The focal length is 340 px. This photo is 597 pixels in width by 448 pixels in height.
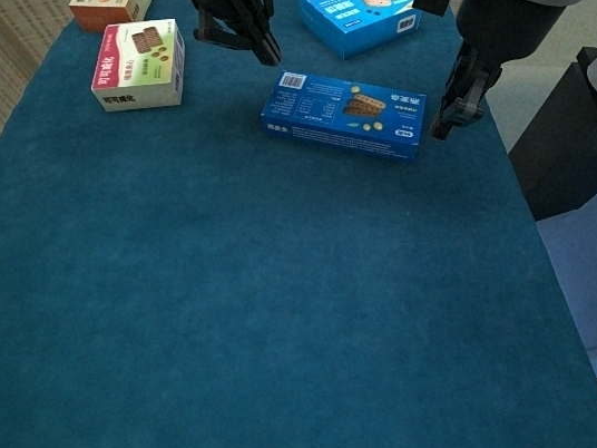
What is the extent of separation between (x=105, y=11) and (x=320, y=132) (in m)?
0.44

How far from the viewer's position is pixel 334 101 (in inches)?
18.25

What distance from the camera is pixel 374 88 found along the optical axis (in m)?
0.47

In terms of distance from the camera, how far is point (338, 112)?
454 millimetres

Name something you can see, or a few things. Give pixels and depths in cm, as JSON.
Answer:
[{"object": "dark blue cookie box", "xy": [381, 135], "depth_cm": 42.9}, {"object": "light blue cookie box", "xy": [336, 17], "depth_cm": 54.7}]

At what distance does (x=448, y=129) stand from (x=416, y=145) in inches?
2.38

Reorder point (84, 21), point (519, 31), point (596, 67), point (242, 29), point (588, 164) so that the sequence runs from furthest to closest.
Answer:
point (84, 21) > point (588, 164) > point (596, 67) > point (242, 29) > point (519, 31)

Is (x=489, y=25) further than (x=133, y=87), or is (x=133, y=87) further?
(x=133, y=87)

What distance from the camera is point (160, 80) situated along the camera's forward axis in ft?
1.64

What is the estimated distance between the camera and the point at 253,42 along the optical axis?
0.40m

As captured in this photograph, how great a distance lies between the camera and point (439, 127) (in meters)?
0.36

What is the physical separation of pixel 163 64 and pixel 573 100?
0.67 meters

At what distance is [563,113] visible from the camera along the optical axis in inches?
21.96

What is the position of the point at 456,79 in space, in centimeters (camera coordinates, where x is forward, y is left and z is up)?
(30.8, -15.3, 13.8)

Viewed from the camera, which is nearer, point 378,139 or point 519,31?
point 519,31

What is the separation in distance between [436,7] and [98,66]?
0.48 metres

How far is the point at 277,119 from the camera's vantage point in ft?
1.50

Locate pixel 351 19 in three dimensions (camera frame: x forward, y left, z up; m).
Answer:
(0.542, -0.090, 0.331)
